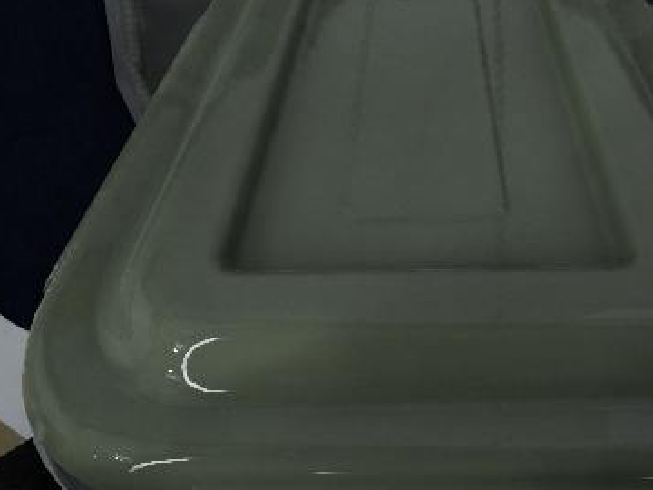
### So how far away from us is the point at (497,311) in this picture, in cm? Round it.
7 cm

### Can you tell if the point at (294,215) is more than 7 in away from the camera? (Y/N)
N

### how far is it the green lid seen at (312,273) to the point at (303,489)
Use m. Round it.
0.02 m

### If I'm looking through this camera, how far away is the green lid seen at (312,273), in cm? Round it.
8 cm

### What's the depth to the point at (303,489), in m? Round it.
0.07 m

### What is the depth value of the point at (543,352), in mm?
66 mm

